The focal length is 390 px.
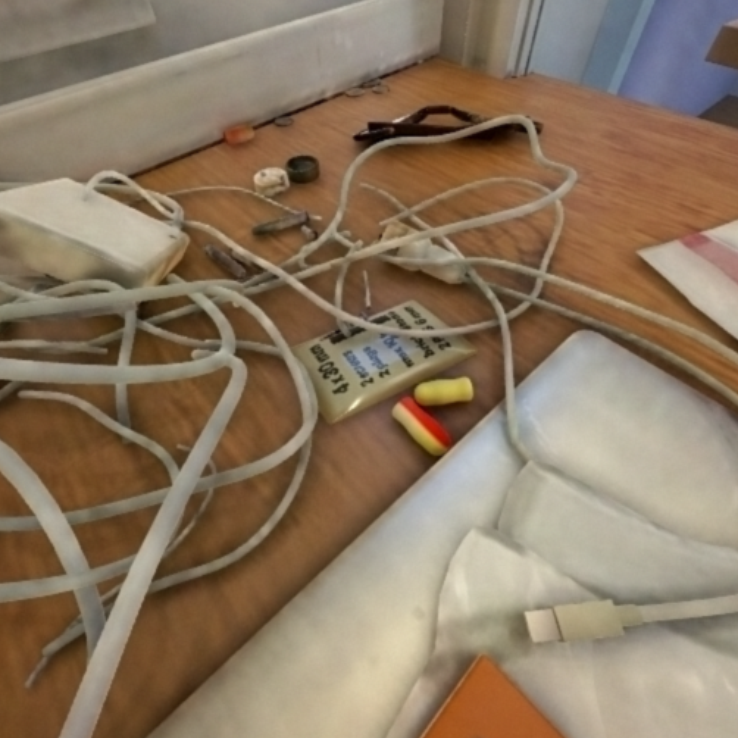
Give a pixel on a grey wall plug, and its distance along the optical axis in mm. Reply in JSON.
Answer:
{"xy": [282, 224], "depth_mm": 259}

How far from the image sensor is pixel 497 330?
204 millimetres

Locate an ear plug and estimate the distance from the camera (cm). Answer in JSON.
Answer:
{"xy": [427, 428], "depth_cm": 16.0}

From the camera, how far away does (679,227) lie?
24.7 centimetres

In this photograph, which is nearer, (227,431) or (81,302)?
(81,302)

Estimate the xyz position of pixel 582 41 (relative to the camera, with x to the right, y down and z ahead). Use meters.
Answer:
(0.239, -0.365, 0.436)

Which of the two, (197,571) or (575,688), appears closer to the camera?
(575,688)

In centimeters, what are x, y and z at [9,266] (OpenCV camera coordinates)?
(-20.1, -5.7, 21.5)

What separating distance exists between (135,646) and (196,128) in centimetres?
36.0

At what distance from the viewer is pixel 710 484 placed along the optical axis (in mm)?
139

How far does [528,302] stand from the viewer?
20.5 cm

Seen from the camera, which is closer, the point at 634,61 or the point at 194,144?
the point at 194,144

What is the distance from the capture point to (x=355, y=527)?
0.487 feet

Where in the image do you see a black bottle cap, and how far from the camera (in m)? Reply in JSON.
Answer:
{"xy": [303, 171], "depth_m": 0.288}

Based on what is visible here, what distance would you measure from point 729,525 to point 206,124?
0.417 meters

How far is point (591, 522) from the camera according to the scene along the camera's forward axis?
0.125 meters

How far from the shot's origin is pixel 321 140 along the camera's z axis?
1.111ft

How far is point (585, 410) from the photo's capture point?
158 millimetres

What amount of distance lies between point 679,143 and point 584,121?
7.6cm

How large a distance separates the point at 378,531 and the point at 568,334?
14.0cm
